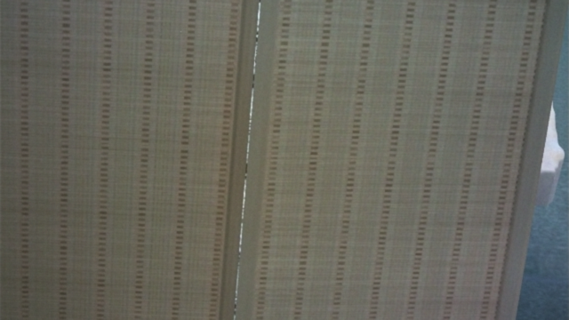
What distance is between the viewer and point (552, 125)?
118.69 inches

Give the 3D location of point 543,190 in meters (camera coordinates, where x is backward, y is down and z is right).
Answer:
(-2.904, 0.053, 0.451)

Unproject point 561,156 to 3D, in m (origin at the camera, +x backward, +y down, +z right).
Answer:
(-2.926, -0.005, 0.486)

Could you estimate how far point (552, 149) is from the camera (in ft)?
9.659

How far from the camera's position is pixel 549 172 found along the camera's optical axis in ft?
9.460

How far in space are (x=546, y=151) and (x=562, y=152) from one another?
29 millimetres

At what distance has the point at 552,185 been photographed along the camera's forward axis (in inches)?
114.96

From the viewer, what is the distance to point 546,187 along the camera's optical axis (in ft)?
9.517

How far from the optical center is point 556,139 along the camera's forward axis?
2976 millimetres

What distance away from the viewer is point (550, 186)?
290.3cm

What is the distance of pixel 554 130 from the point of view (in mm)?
3002

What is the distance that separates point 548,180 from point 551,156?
54mm

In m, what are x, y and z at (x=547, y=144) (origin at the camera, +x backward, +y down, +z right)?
(-2.958, -0.028, 0.466)

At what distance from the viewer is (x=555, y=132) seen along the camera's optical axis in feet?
9.833
